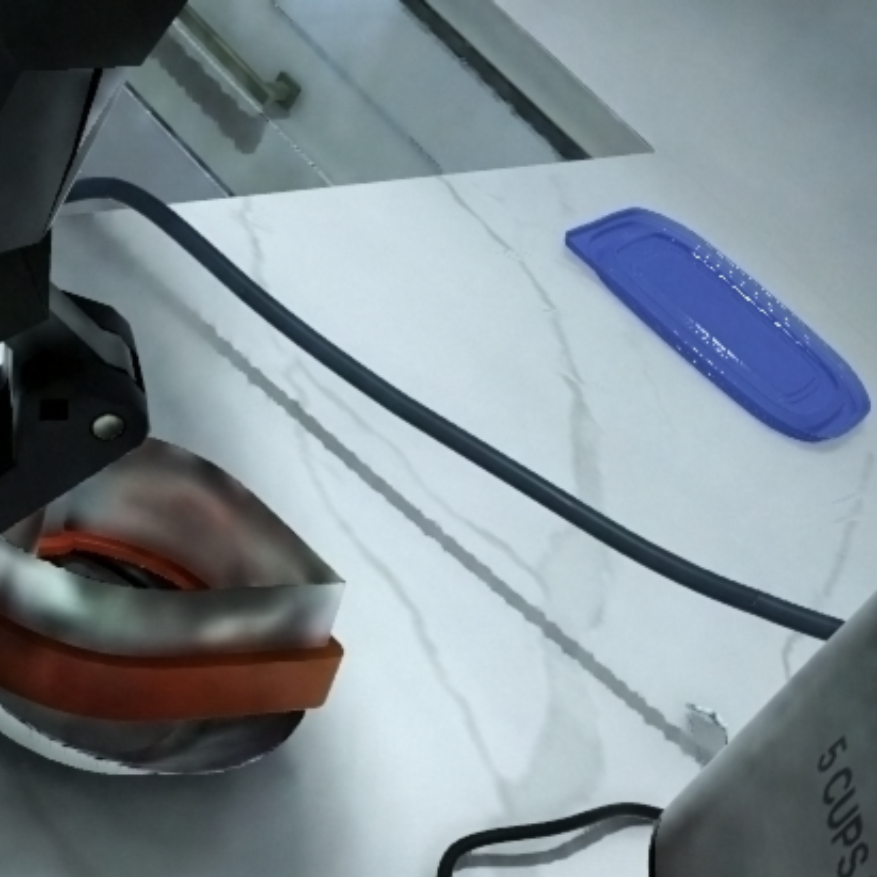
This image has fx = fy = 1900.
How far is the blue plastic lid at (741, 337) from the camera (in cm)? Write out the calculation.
Actual span ≈ 16.4 cm
Edge pixels: (600, 217), (849, 430)
Span in the image = √((849 - 600)² + (430 - 217)²) = 328 px
Depth = focal length · actual span / span in the image = 1900 · 16.4 / 328 = 95.0 cm
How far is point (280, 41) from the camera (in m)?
1.267
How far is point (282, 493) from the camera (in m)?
0.673
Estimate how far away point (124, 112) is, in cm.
136.5
